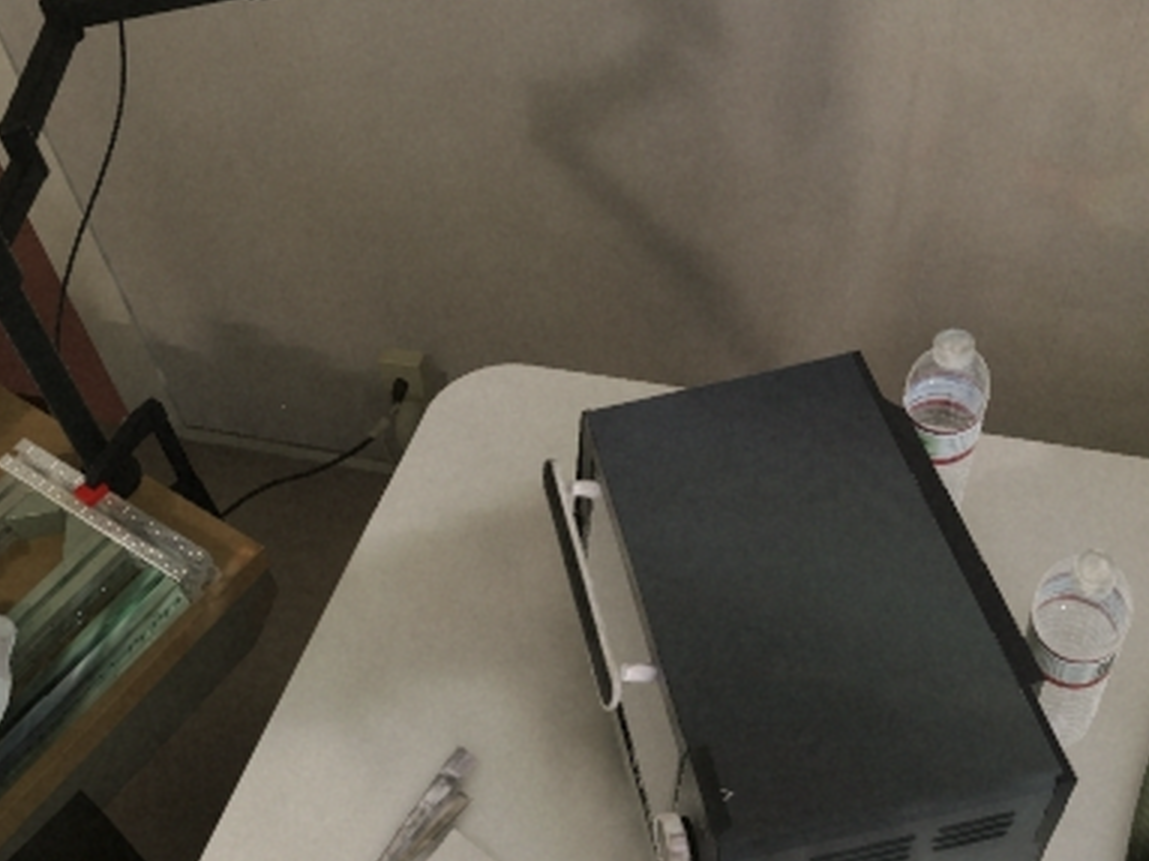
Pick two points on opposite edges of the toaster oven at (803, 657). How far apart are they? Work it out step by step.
Actual span ~ 26.3 cm
Edge pixels: (603, 705), (1007, 609)
Span in pixels = sqrt((1007 - 603)**2 + (705 - 609)**2) = 415 px
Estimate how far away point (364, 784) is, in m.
1.019
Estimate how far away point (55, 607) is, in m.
1.128
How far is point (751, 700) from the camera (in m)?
0.789
